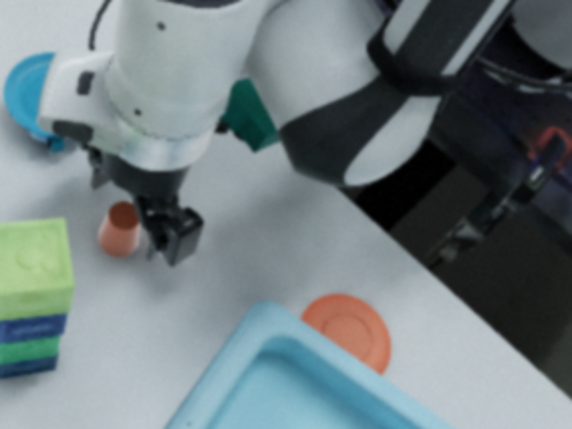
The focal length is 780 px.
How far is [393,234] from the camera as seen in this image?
142.8 centimetres

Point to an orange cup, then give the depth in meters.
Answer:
(119, 224), 0.713 meters

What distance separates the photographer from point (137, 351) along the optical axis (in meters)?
0.719

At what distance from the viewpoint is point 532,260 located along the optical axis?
1495 millimetres

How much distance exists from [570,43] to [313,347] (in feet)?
1.349

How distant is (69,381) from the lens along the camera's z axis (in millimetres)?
687

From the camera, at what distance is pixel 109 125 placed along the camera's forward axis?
53.2 centimetres

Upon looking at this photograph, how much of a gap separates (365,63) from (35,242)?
0.249 m

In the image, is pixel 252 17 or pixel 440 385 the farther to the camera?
pixel 440 385

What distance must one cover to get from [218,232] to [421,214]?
0.735m

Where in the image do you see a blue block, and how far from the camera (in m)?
(3,329), 0.551 m

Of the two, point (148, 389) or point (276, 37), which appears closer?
point (276, 37)

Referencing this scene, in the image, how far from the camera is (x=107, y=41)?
2.849 ft

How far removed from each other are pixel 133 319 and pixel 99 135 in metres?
0.246

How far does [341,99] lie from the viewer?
0.470 meters

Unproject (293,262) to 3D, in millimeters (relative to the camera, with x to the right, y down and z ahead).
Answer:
(6, 50, 813)

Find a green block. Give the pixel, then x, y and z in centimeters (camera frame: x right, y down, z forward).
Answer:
(15,250), at (-18.5, 2.5, 51.1)

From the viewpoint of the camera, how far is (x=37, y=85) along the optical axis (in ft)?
2.500

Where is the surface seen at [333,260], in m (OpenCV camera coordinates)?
(0.048, 0.049, 0.829)

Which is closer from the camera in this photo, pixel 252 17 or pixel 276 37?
pixel 252 17
